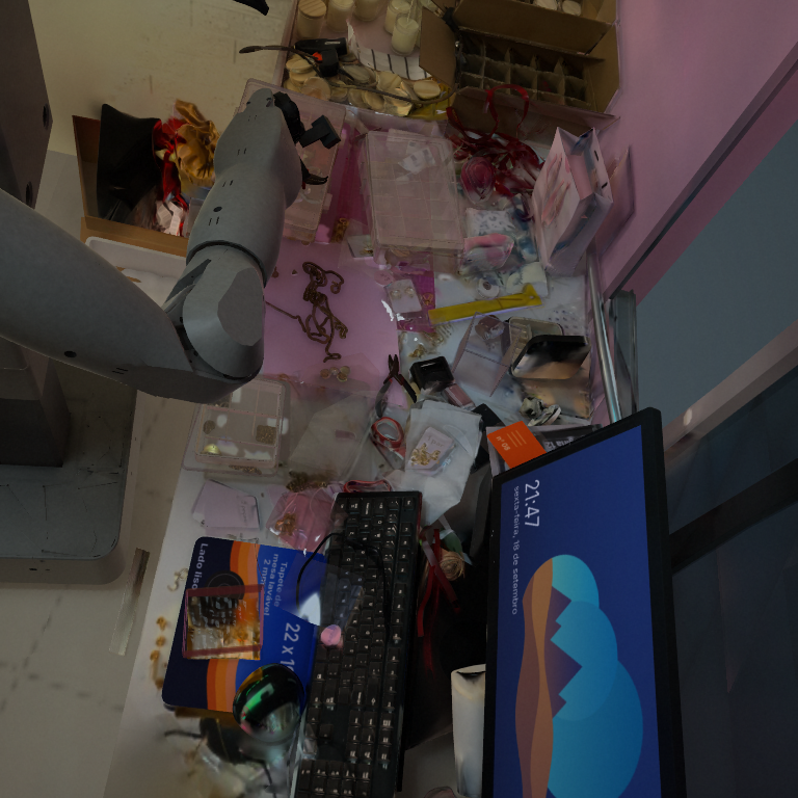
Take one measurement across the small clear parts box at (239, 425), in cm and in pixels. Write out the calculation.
Actual span ≈ 12.7 cm
Endpoints: (194, 421), (282, 430)
Span in the image = √((282 − 194)² + (430 − 421)²) = 88 px
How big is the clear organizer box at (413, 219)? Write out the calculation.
Actual span ≈ 25.3 cm
Endpoints: (400, 134), (422, 271)
Span in the image = √((422 − 400)² + (271 − 134)²) = 139 px
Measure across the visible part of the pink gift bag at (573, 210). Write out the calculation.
Actual span ≈ 23.8 cm
Endpoints: (573, 135), (573, 273)
Span in the image = 273 − 135 = 138 px
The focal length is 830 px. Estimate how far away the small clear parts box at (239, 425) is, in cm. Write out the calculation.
Depth = focal length × actual span ÷ span in the image = 830 × 12.7 ÷ 88 = 119.8 cm
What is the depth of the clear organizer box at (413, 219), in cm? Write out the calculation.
Depth = focal length × actual span ÷ span in the image = 830 × 25.3 ÷ 139 = 151.1 cm
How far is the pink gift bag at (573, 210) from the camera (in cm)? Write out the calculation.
Depth = focal length × actual span ÷ span in the image = 830 × 23.8 ÷ 138 = 143.1 cm
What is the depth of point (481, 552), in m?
1.150
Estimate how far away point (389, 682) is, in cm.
105.5
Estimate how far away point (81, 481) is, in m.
1.663
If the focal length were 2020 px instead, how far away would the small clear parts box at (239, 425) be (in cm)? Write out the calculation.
Depth = focal length × actual span ÷ span in the image = 2020 × 12.7 ÷ 88 = 291.5 cm
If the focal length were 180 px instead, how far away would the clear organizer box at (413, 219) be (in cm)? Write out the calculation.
Depth = focal length × actual span ÷ span in the image = 180 × 25.3 ÷ 139 = 32.8 cm
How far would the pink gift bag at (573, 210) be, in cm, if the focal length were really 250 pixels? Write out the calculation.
Depth = focal length × actual span ÷ span in the image = 250 × 23.8 ÷ 138 = 43.1 cm
